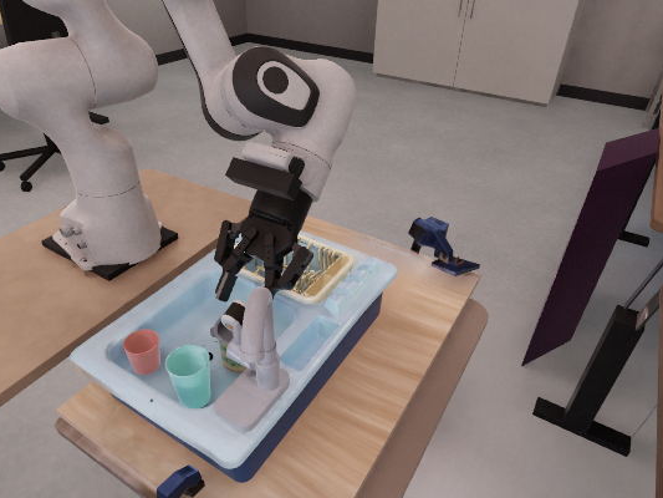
(1) Please estimate how far the red cup at (148, 340) lies from the green cup at (190, 371).
(a) 8.4 centimeters
(b) 5.4 centimeters
Solution: (a) 8.4 centimeters
(2) Please tell me the depth of the gray toy faucet spout at (255, 313) as seen from the camera.
(a) 41.1 centimeters
(b) 20.9 centimeters
(c) 80.5 centimeters
Solution: (a) 41.1 centimeters
(3) If I'm looking through this camera, how far away is the spot at pixel (85, 186)?
(a) 80.4 centimeters
(b) 36.8 centimeters
Solution: (a) 80.4 centimeters
